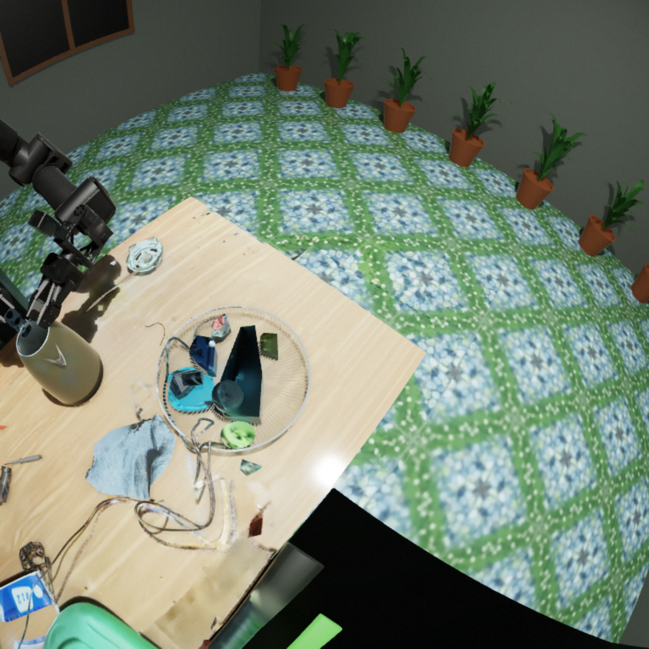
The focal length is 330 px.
Operator: Guess how far the long grey-brown cord at pixel (209, 483) is from the lens.
Robot: I'd estimate 540 mm.
Operator: ok so the pale slotted disc at pixel (145, 248) and the dark wedge-shaped block at pixel (244, 371), which one is further away from the camera in this shot
Robot: the pale slotted disc
Operator: So how far is the long grey-brown cord at pixel (209, 483) from the spot at pixel (193, 406)?
Robot: I'd say 164 mm.
Operator: Please give distance of the dark blue block at pixel (204, 350) from the olive-beige kettle at pixel (67, 357).
Robot: Around 295 mm.
Operator: What is the distance between the camera and the olive-beige kettle at pixel (67, 357)?
Robot: About 506 mm.
